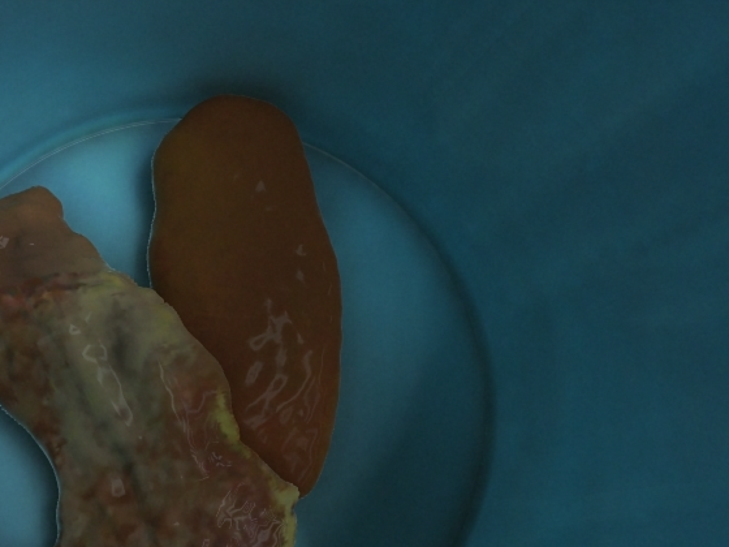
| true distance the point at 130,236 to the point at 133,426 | 37 millimetres. |
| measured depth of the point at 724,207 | 91 millimetres. |
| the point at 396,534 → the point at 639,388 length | 49 millimetres. |
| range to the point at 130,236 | 118 millimetres. |
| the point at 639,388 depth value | 102 millimetres. |
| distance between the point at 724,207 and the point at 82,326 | 87 millimetres. |
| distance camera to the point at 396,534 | 120 millimetres. |
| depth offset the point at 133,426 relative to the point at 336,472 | -26 millimetres. |
